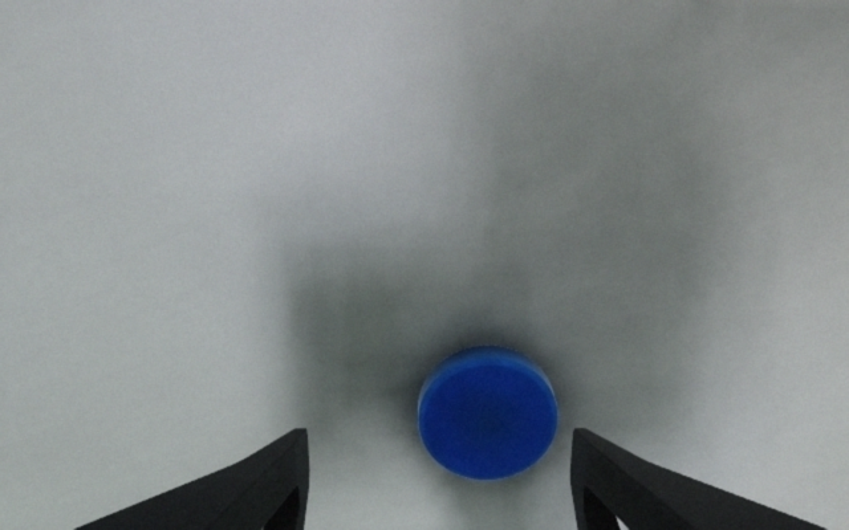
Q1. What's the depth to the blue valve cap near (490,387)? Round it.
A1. 20 centimeters

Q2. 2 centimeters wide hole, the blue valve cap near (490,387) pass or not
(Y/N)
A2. N

